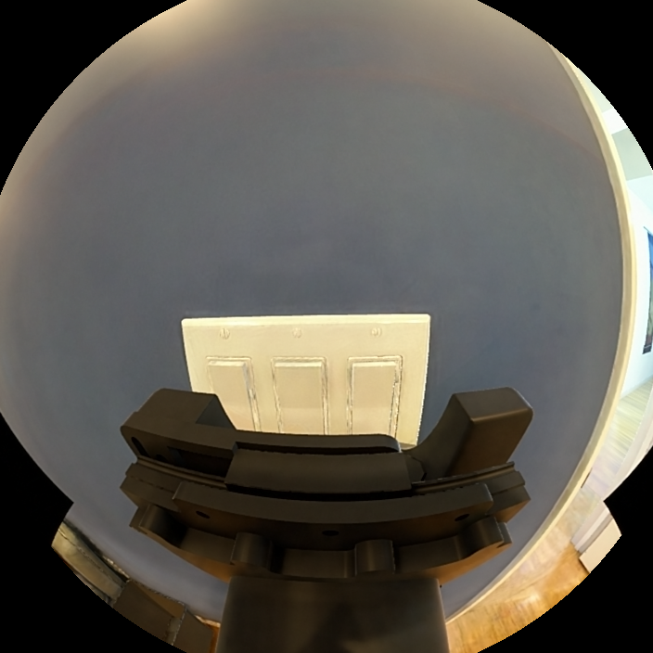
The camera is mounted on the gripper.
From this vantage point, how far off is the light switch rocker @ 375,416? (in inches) 5.9 in
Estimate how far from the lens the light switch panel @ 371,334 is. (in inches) 5.6 in
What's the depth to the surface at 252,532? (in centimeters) 2.8 cm
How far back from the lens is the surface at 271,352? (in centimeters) 14.5 cm
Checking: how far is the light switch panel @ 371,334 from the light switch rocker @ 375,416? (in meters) 0.054 m
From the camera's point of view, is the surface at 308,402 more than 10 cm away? yes
